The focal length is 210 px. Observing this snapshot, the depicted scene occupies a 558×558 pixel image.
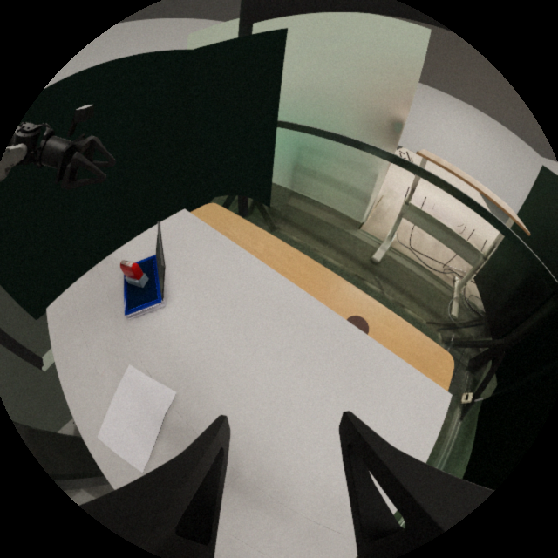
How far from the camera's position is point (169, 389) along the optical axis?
0.829 ft

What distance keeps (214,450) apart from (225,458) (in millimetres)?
18

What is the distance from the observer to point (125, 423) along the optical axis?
202 millimetres

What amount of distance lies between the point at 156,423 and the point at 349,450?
292 millimetres

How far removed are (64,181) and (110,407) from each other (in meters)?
0.381

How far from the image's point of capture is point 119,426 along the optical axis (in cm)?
19.5

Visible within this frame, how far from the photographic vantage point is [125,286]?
13.58 inches

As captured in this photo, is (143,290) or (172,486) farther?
(143,290)

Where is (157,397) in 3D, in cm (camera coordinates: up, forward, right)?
(-17.8, 24.1, -18.3)

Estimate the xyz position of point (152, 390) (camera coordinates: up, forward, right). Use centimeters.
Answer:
(-17.0, 24.7, -19.4)

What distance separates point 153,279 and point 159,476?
399mm

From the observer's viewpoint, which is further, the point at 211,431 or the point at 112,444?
the point at 112,444

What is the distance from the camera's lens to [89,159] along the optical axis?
245mm

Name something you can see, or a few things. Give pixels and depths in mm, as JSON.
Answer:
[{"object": "red stamp", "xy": [139, 276], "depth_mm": 335}]

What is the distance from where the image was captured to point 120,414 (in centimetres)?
20.9

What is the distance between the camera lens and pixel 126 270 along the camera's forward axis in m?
0.316

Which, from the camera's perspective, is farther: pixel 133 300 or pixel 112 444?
pixel 133 300

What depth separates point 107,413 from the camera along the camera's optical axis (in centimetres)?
20.2
